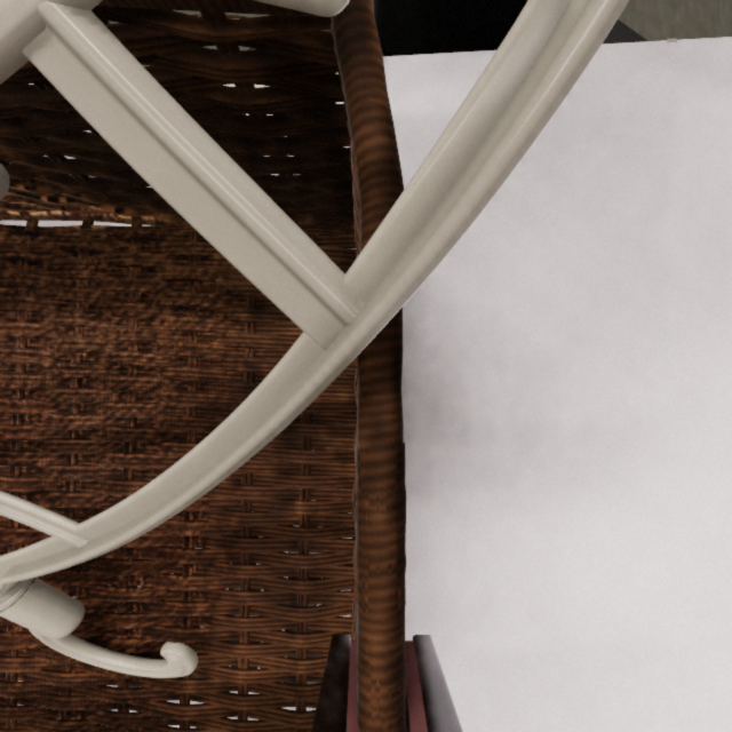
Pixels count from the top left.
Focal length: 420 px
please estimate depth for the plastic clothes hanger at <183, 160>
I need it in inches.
It's roughly 2.1 inches from the lens.

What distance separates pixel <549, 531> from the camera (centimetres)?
Approximately 23.6 centimetres.

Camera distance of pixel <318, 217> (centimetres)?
Around 18.4 centimetres.

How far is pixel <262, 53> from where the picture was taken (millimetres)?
It's roughly 90 millimetres from the lens.

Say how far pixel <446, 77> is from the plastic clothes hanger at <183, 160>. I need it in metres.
Best guess: 0.245 metres.

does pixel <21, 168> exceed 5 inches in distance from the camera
yes

